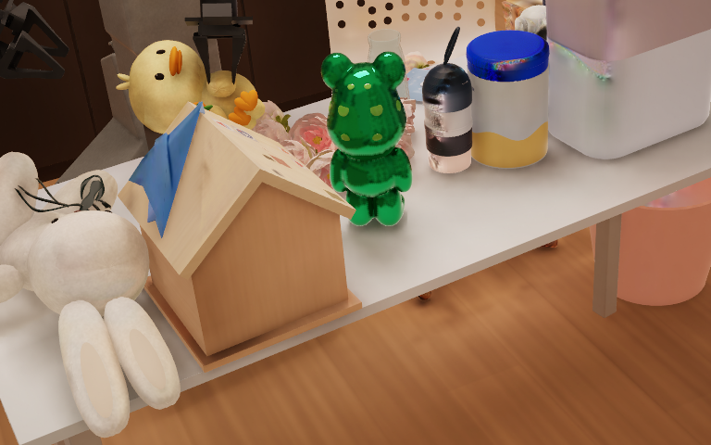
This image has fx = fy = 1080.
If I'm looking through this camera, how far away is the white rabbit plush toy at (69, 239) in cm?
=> 139 cm
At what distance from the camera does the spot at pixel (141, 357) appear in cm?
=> 131 cm
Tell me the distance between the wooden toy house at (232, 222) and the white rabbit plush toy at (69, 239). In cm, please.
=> 24 cm
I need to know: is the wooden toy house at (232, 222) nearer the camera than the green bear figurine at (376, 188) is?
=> yes
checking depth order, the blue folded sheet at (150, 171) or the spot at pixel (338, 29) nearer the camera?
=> the blue folded sheet at (150, 171)
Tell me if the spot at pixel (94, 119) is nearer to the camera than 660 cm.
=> yes
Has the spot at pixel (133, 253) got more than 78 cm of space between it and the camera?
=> yes
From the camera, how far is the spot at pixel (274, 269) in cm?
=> 137 cm
